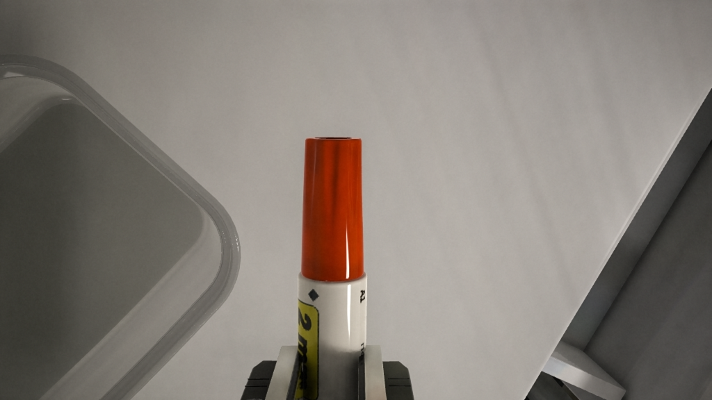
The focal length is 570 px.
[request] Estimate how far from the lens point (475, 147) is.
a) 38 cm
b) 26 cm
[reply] b
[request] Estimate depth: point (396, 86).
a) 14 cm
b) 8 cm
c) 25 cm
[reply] c
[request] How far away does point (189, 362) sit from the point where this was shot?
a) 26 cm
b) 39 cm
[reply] a
